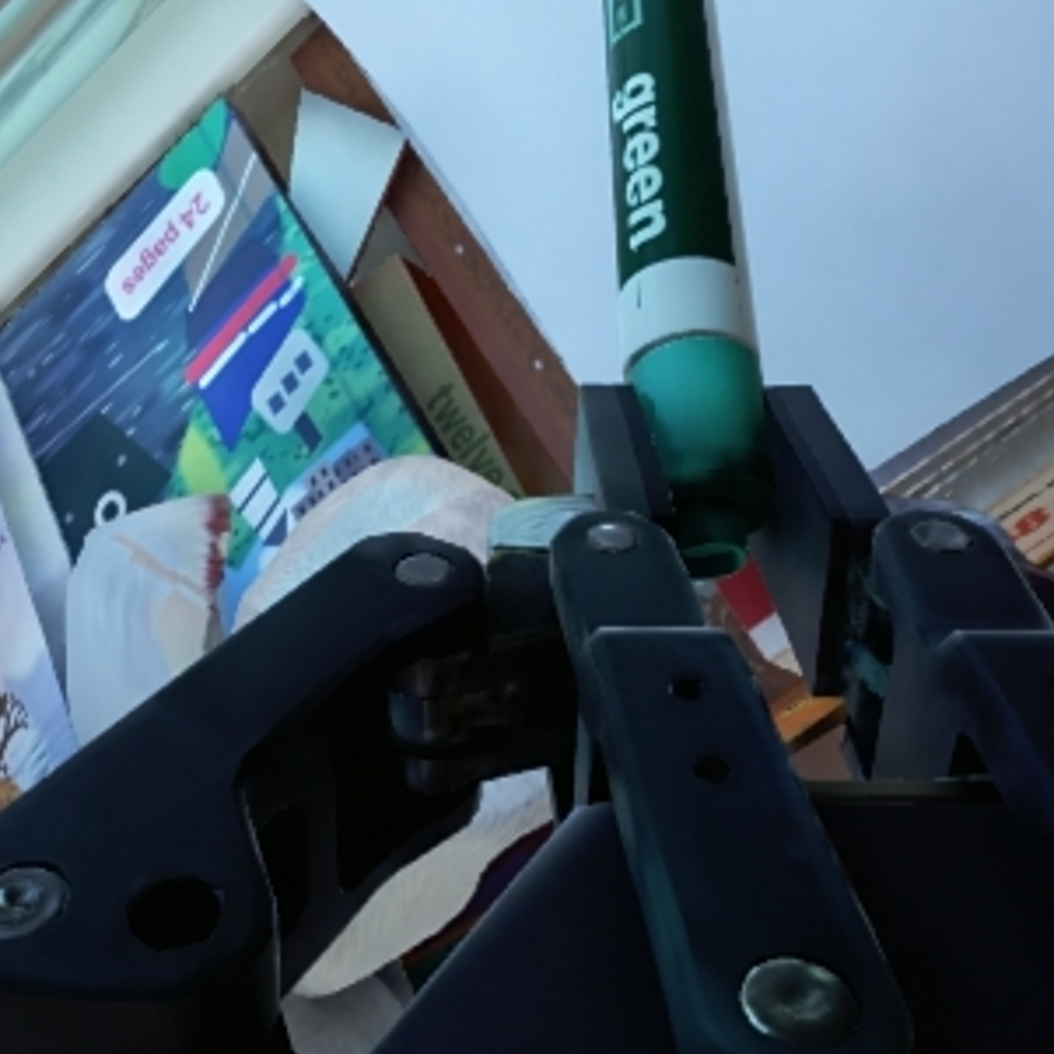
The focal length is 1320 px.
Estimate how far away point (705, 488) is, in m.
0.154
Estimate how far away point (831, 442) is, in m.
0.149
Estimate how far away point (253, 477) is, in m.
0.394
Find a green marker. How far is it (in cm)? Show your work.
Location: (667, 299)
Opposite edges: (609, 134), (731, 119)
Size in the image = √((731 - 609)² + (134 - 119)²) = 123 px
Physical size ≈ 1.7 cm
Distance = focal length · physical size / size in the image = 1320 · 1.7 / 123 = 18.2 cm
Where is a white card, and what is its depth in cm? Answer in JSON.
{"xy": [344, 180], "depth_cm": 41.3}
